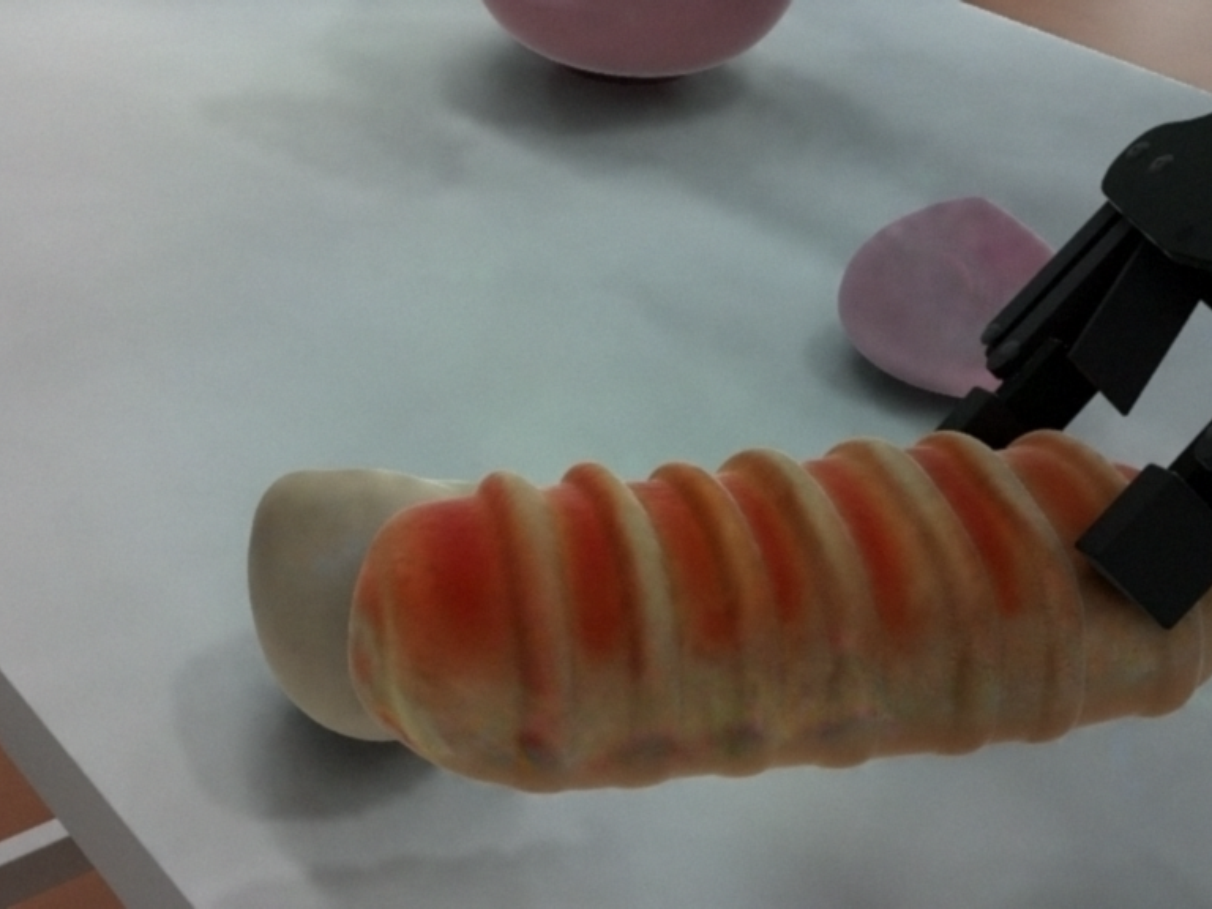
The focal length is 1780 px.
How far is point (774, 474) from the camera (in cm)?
28.6
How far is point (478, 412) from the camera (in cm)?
48.3
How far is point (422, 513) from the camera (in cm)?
28.3
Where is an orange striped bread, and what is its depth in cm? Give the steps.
Pixel: (917, 568)
Opposite edges: (783, 453), (811, 765)
Size in pixels = √((811 − 783)² + (765 − 453)²) = 313 px
Real size ≈ 5.1 cm
Distance from the camera = focal length × real size ÷ size in pixels = 1780 × 5.1 ÷ 313 = 29.0 cm
